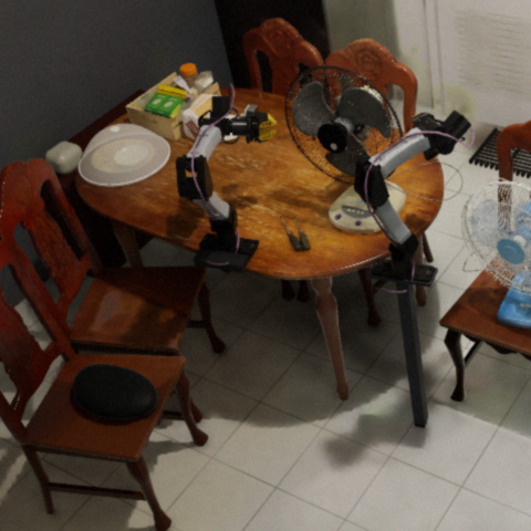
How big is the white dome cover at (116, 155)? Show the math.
Real size ~ 32.5 cm
Edge pixels: (82, 155), (170, 155)
Apparent size = 170 - 82 = 88 px
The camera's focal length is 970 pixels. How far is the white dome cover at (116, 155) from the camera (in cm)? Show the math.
Depth = focal length * real size / apparent size = 970 * 32.5 / 88 = 358.2 cm
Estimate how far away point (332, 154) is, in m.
3.108
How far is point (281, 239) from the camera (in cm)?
330.9
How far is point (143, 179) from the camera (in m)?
3.654
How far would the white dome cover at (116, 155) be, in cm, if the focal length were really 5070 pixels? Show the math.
Depth = focal length * real size / apparent size = 5070 * 32.5 / 88 = 1872.4 cm
